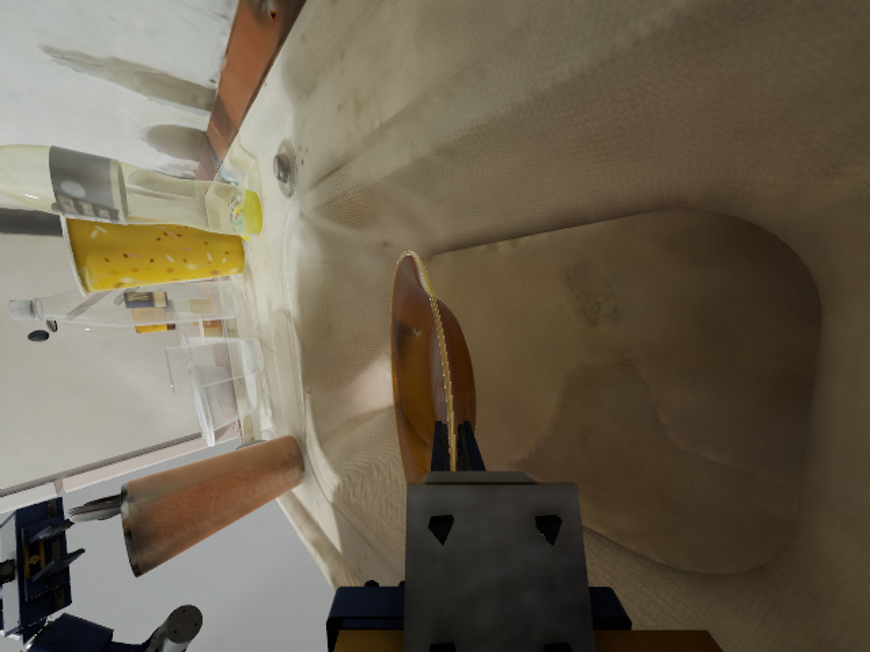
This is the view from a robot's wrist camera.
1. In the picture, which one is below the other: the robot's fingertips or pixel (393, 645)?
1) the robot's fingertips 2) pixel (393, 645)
2
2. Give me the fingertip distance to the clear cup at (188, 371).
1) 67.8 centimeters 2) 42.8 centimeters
2
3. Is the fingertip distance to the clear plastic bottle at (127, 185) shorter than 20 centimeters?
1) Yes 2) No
2
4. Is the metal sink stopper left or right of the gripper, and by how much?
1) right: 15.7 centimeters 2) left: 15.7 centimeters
2
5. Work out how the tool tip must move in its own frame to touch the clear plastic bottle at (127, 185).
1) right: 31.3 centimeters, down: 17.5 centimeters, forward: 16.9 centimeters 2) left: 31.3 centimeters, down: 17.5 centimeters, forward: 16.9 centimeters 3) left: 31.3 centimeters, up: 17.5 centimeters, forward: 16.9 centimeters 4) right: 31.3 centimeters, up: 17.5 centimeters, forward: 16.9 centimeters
3
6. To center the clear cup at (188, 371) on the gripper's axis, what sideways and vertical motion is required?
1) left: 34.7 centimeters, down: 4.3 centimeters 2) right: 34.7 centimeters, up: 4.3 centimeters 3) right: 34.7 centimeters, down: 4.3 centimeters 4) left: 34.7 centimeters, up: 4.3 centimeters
1
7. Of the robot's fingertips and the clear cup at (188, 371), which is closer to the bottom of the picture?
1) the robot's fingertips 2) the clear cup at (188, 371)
1
